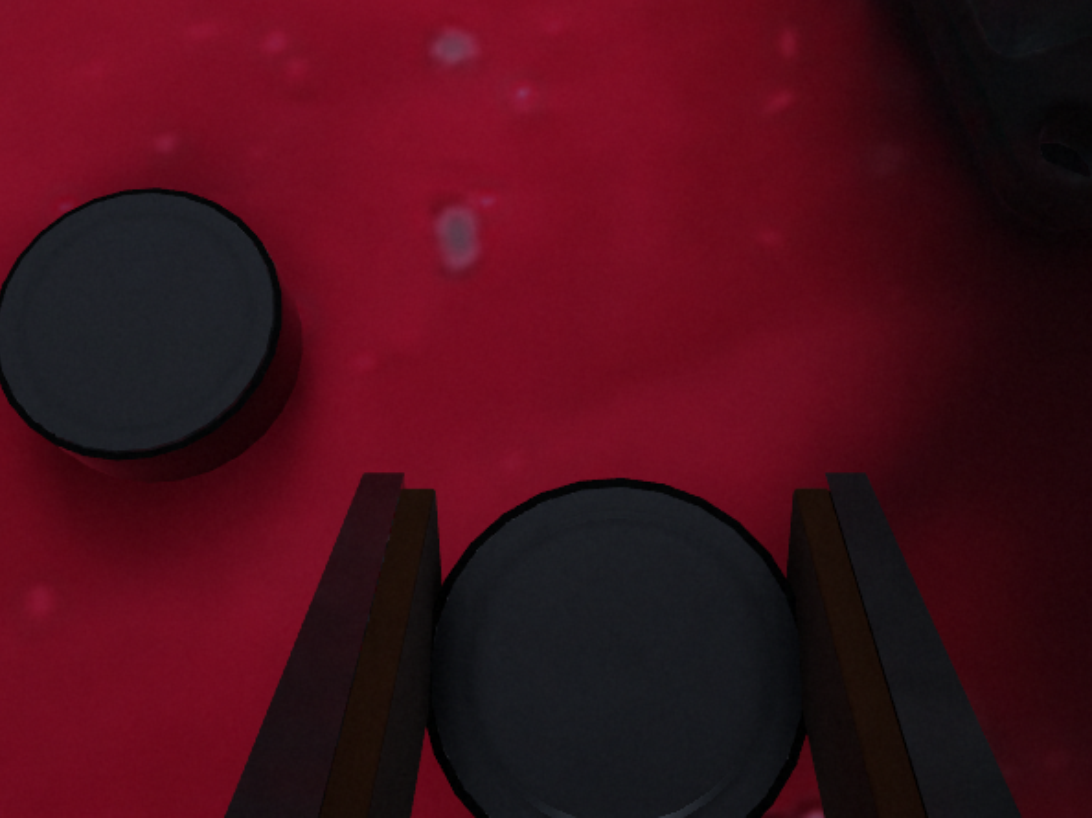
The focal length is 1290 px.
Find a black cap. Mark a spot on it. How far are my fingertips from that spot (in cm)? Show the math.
Where the fingertips would meet: pixel (613, 551), depth ≈ 12.1 cm
Black cap: pixel (153, 302), depth ≈ 15.5 cm
Forward = object depth - fingertip depth = 15.5 - 12.1 = 3.4 cm
Right of the fingertips ≈ -5.5 cm
Down from the fingertips ≈ -2.5 cm
Total distance = √(forward² + right² + down²) = √(3.4² + (-5.5)² + (-2.5)²) = 6.9 cm
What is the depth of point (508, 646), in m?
0.114
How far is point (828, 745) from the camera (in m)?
0.100
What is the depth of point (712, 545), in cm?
11.7
